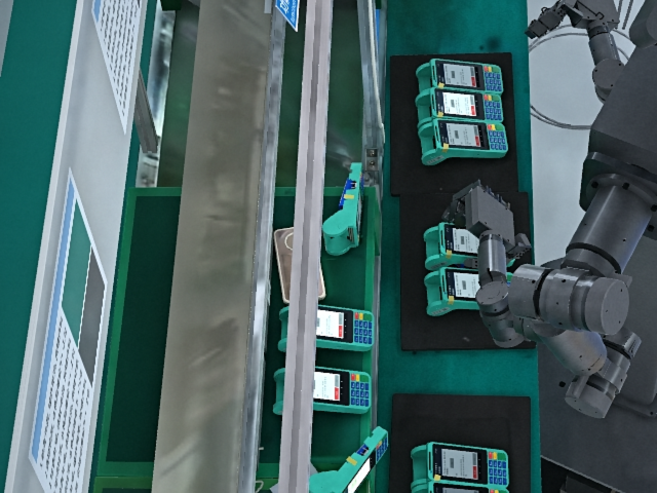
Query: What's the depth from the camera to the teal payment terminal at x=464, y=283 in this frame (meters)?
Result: 3.36 meters
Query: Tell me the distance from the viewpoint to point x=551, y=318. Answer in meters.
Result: 2.70 meters
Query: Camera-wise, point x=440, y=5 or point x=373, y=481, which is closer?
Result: Point x=373, y=481
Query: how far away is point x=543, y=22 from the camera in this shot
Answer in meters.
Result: 3.51 meters
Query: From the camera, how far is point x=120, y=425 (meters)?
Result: 3.19 meters
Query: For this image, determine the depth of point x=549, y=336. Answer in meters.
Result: 2.80 meters
